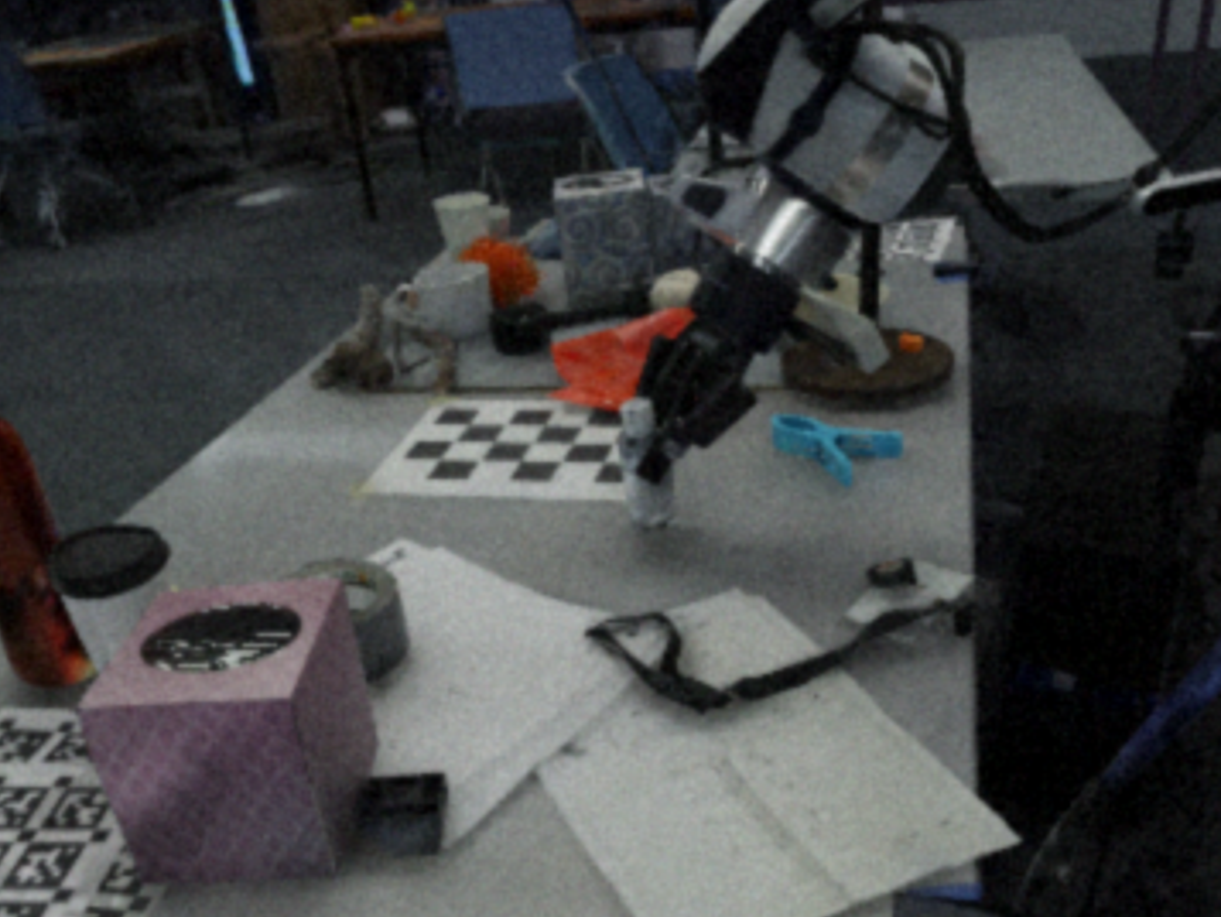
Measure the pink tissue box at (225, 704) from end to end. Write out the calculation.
Actual size ≈ 17.0 cm
Opposite edges: (215, 585), (240, 882)
Apparent size = sqrt((240 - 215)^2 + (882 - 585)^2) = 298 px
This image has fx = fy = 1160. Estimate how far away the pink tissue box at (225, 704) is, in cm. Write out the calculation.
Depth = focal length * actual size / apparent size = 1160 * 17.0 / 298 = 66.2 cm
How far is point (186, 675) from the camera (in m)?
0.608
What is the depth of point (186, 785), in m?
0.618
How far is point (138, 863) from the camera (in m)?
0.652
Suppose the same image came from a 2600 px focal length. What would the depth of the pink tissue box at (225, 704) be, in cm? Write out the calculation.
Depth = focal length * actual size / apparent size = 2600 * 17.0 / 298 = 148.3 cm
